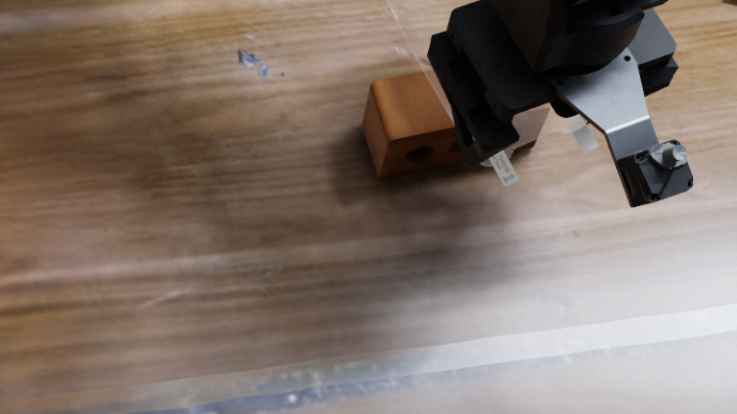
> Find out if the clear plastic screen protector seen at (580, 133) is farther than 200 centimetres from the camera
(Y/N)
N.
> Depth of the surface at (697, 341) from the viewer? Answer in centimeters. Roughly is fine.
About 95 centimetres.
> I'd like the distance from the camera to the surface at (9, 292). Answer in centimeters. Roughly is fine.
About 92 centimetres.
> Give the depth of the surface at (459, 274) relative to the camera. Answer in centimeters. Roughly is fine.
About 95 centimetres.
> Compute the depth of the surface at (497, 275) in camera coordinates. Answer in centimeters. Roughly is fine.
About 95 centimetres.
